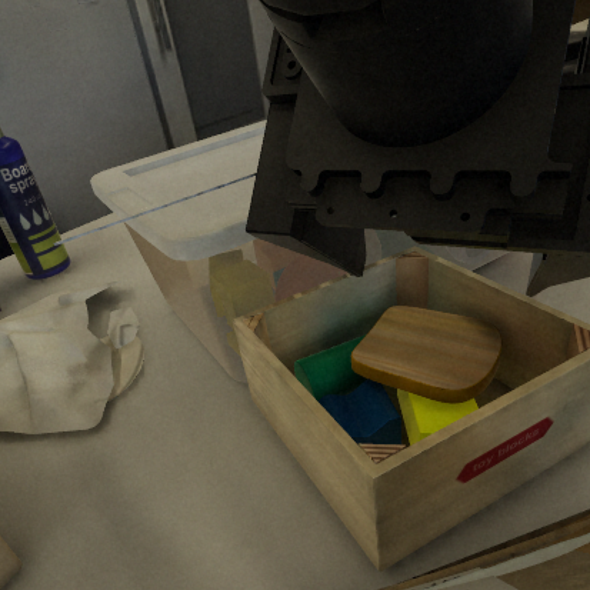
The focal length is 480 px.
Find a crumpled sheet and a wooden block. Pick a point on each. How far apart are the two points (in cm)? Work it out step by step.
Crumpled sheet: pixel (42, 387), depth ~ 31.9 cm
Wooden block: pixel (436, 355), depth ~ 24.4 cm
Gap in the image plane ~ 23.8 cm
Depth gap = 31.9 - 24.4 = 7.5 cm
Straight-line distance = sqrt(gap in the image plane**2 + depth gap**2) = sqrt(23.8**2 + 7.5**2) = 25.0 cm
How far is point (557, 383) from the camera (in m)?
0.19
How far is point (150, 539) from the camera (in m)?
0.23
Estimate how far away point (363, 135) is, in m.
0.14
